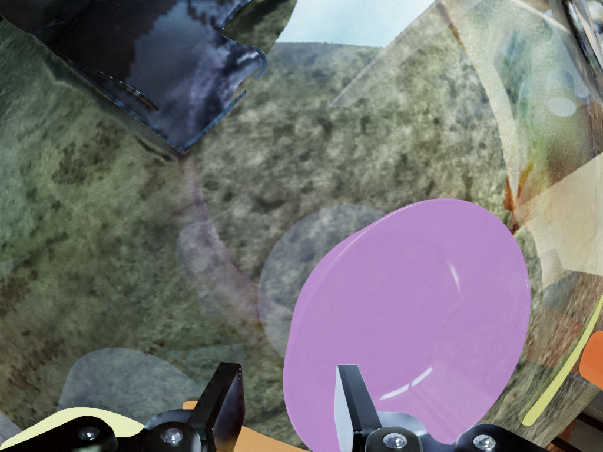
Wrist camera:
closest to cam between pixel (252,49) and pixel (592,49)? pixel (252,49)
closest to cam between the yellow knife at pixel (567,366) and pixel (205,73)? pixel (205,73)
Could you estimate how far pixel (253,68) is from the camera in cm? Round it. 13 cm
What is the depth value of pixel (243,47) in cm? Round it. 12 cm
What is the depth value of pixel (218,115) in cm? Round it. 12 cm
